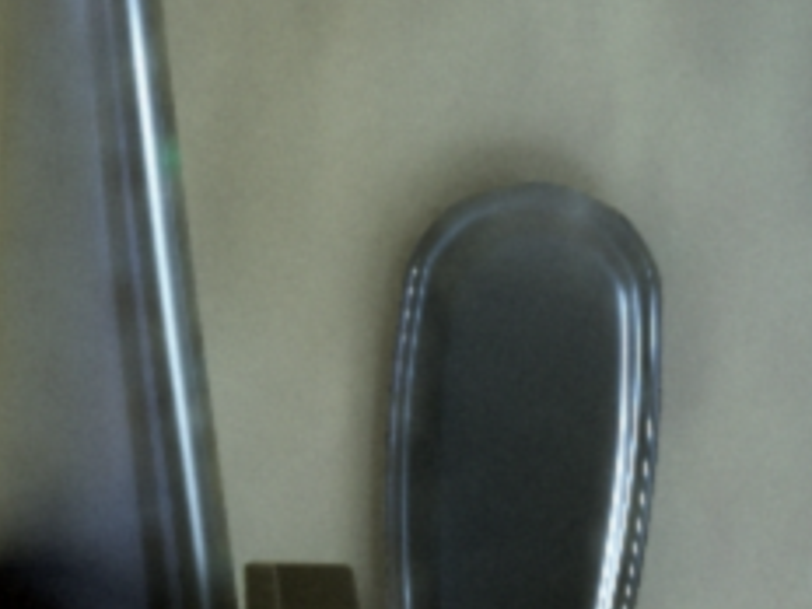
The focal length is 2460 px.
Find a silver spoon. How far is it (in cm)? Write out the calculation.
Position in the image: (481, 299)
Opposite edges: (385, 481), (650, 503)
Size in pixels = √((650 - 385)² + (503 - 481)²) = 266 px
Real size ≈ 2.2 cm
Depth = focal length · real size / size in pixels = 2460 · 2.2 / 266 = 20.3 cm
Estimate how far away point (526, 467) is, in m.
0.20
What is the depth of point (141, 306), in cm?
13.3
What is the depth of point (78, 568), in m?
0.14
